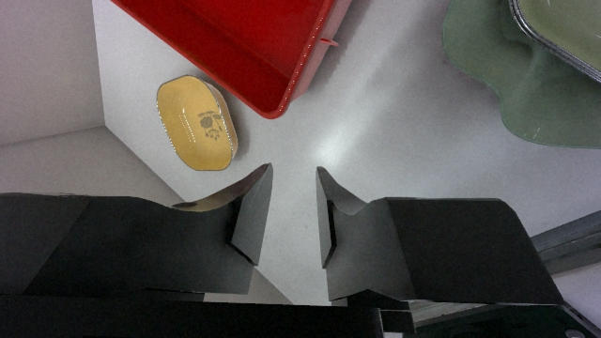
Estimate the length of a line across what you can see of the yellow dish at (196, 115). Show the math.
True size ≈ 14.6 cm
Edge pixels: (179, 76), (217, 170)
Size in the image = sqrt((217 - 179)^2 + (170 - 76)^2) = 101 px
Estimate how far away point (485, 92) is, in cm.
17.6
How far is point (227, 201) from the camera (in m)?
0.08
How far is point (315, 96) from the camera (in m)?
0.24
